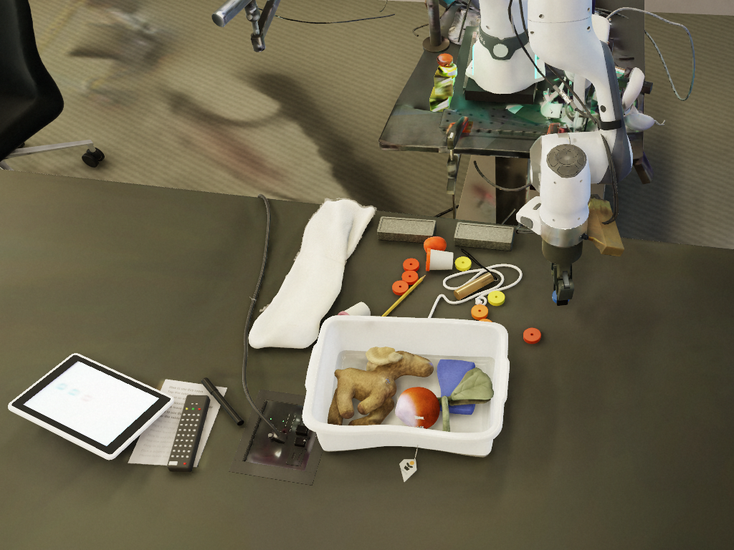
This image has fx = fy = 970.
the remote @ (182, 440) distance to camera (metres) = 1.85
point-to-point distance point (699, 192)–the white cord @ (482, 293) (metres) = 1.47
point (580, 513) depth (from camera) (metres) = 1.69
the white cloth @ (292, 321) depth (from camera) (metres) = 1.99
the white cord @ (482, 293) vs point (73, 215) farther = point (73, 215)
